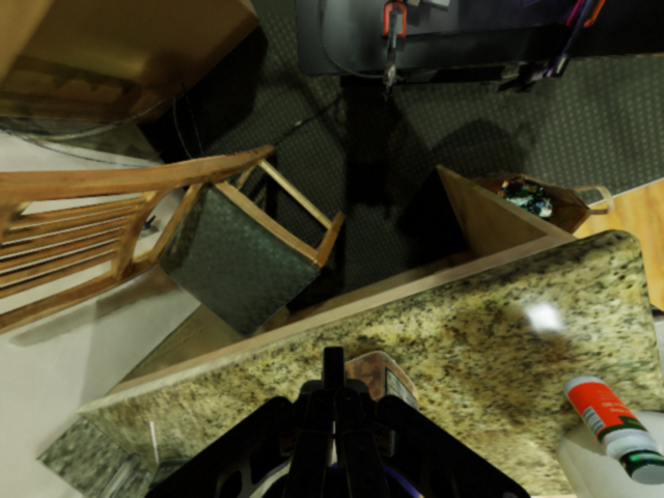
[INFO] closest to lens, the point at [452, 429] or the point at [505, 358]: The point at [505, 358].
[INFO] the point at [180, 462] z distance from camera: 66.9 cm.
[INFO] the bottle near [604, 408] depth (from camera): 31.7 cm.
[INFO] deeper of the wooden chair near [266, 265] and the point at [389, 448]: The wooden chair near [266, 265].
